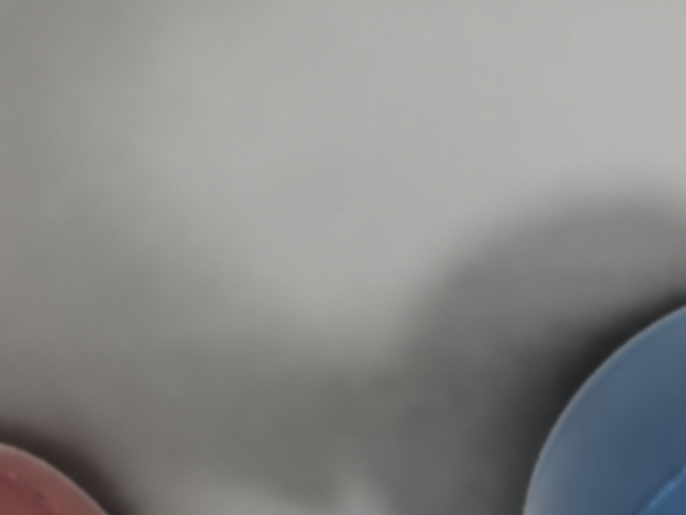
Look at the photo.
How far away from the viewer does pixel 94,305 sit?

roughly 13.4 centimeters

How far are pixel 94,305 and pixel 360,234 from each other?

roughly 6.8 centimeters

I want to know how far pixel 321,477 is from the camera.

roughly 13.1 centimeters

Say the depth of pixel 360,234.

roughly 12.0 centimeters

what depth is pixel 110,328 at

roughly 13.4 centimeters

